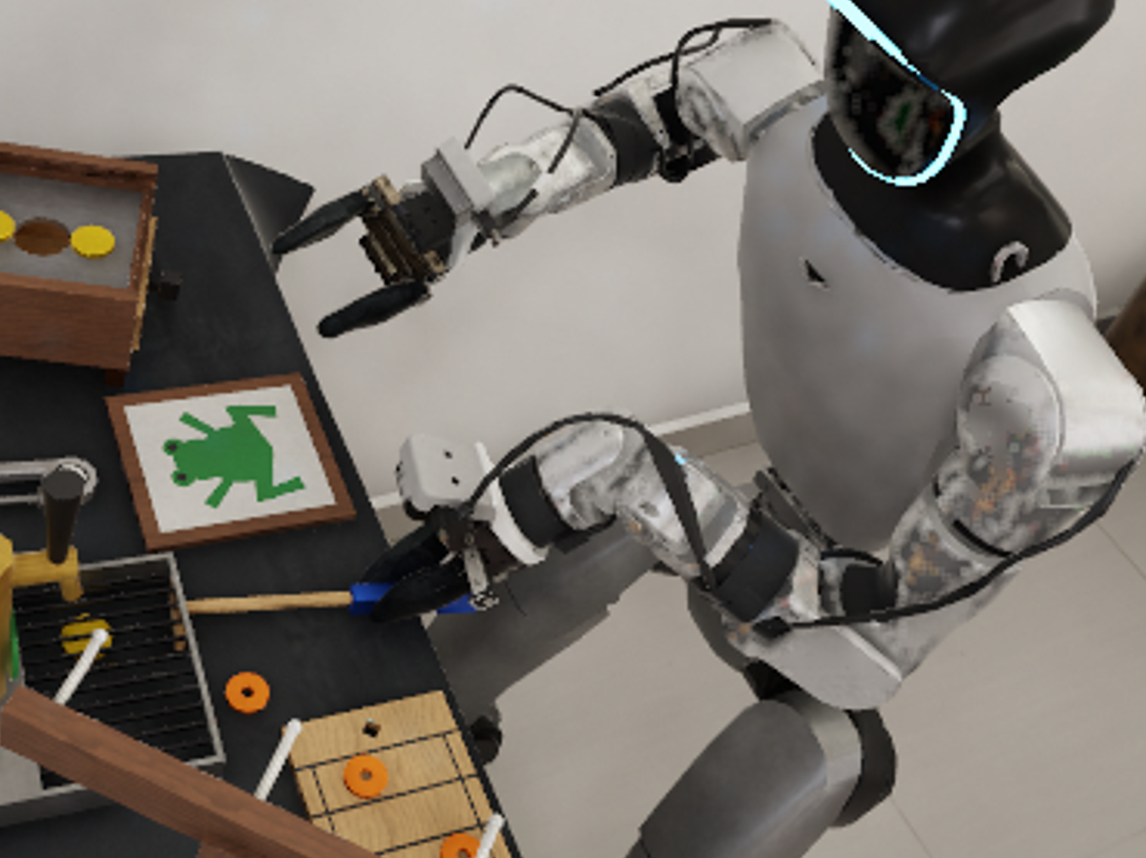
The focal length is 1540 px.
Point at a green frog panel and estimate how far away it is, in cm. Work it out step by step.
Pixel: (199, 494)
Endpoints: (124, 476), (328, 442)
Size in the image = sqrt((328 - 124)**2 + (476 - 442)**2) = 207 px
True size ~ 14.3 cm
Distance = focal length * true size / size in the image = 1540 * 14.3 / 207 = 106.4 cm
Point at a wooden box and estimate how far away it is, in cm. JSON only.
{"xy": [35, 187], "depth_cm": 110.7}
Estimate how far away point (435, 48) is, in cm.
140.9
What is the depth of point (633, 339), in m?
1.918
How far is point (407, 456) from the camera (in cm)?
90.3
